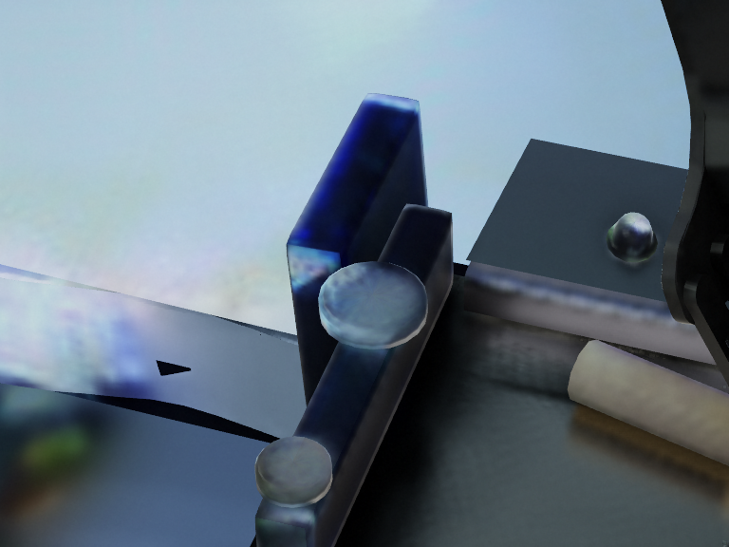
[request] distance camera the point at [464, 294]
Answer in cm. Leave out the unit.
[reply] 60.4
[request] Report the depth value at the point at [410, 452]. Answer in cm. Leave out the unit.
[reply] 58.0
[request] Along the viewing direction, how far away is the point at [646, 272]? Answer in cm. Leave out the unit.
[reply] 59.9
